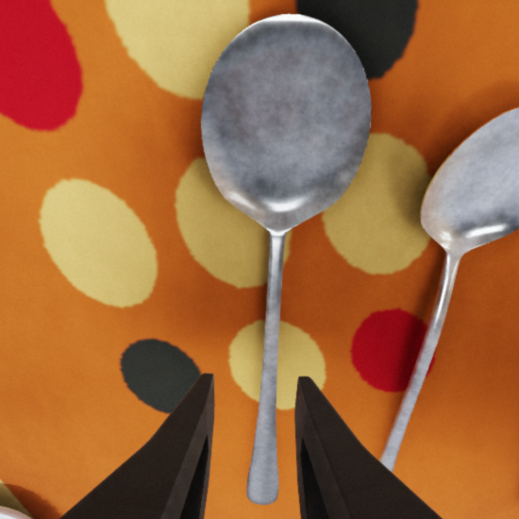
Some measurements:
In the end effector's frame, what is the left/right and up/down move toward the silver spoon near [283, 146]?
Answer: 0.7cm to the right, 5.8cm up
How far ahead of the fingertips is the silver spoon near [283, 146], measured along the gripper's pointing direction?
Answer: 2.9cm
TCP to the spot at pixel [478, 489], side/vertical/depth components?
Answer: 9.7cm to the right, 8.9cm down, 3.2cm forward
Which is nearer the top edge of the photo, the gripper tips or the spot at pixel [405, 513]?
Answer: the gripper tips
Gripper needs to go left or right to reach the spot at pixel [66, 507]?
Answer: left
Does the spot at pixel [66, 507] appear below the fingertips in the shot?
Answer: yes
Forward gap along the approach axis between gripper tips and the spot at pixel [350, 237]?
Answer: 3.4cm
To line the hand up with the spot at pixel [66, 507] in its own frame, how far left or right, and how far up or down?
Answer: 8.8cm to the left, 10.7cm down
